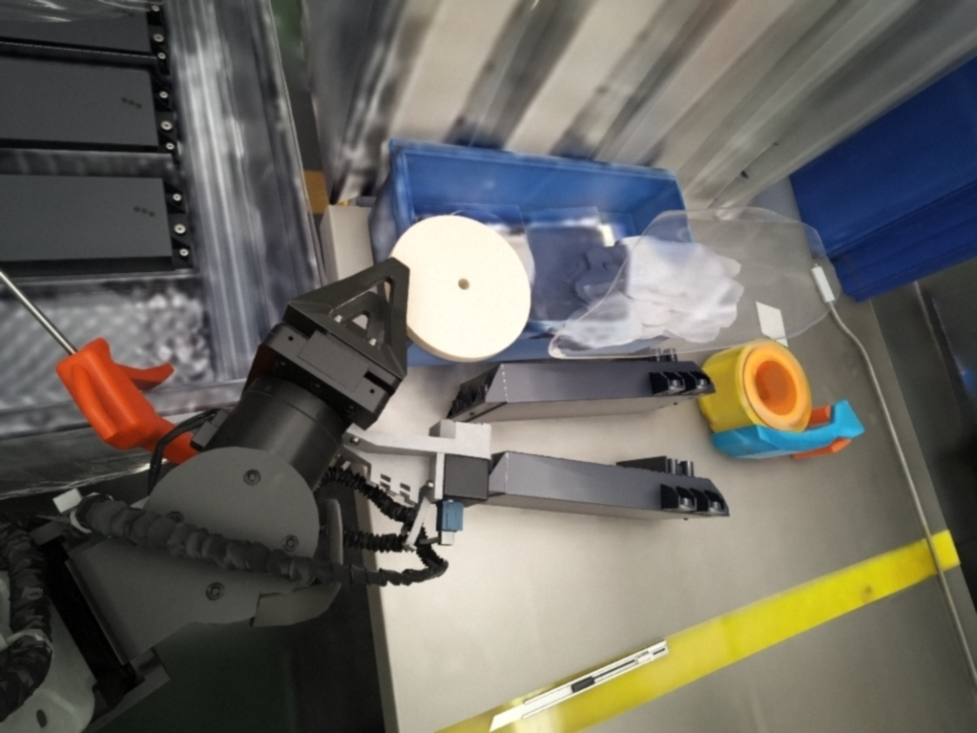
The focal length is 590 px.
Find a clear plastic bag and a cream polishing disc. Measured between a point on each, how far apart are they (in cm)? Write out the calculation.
Clear plastic bag: at (785, 265), depth ≈ 44.2 cm
Cream polishing disc: at (465, 318), depth ≈ 38.0 cm
Difference across the image ≈ 24.1 cm
Depth difference = 44.2 - 38.0 = 6.2 cm
Distance = √(difference across the image² + depth difference²) = √(24.1² + 6.2²) = 24.9 cm
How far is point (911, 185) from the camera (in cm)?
64.2
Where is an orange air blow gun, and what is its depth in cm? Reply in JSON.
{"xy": [127, 412], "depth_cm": 32.3}
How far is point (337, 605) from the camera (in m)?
1.042
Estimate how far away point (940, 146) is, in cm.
61.8
